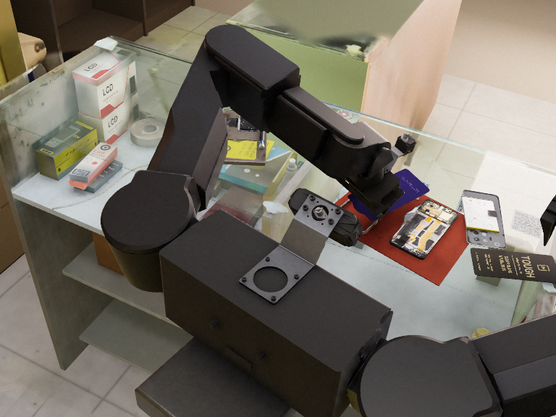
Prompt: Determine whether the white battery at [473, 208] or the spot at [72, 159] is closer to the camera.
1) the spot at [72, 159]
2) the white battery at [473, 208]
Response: 2)

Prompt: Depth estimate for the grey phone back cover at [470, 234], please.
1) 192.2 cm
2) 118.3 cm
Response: 2)

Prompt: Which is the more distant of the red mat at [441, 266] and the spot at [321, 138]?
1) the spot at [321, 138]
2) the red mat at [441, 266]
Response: 2)

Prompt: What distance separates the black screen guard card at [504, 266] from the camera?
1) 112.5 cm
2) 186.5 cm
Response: 1)

